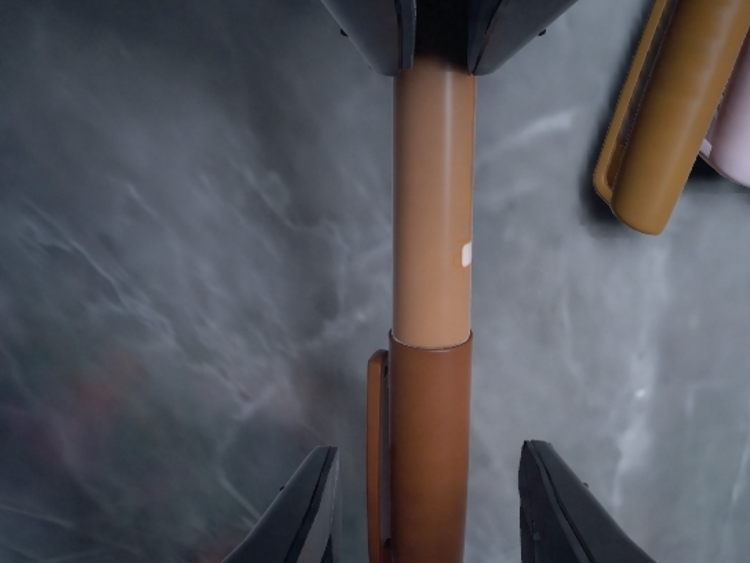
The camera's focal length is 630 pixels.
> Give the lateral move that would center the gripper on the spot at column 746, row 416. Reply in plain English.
To be in line with the spot at column 746, row 416, the fingertips should slide 7.9cm to the right.
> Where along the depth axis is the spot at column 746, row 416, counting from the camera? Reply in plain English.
The camera's distance to the spot at column 746, row 416 comes out to 15.6cm.
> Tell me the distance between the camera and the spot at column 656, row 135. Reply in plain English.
From the lens, the spot at column 656, row 135 is about 11.7cm away.
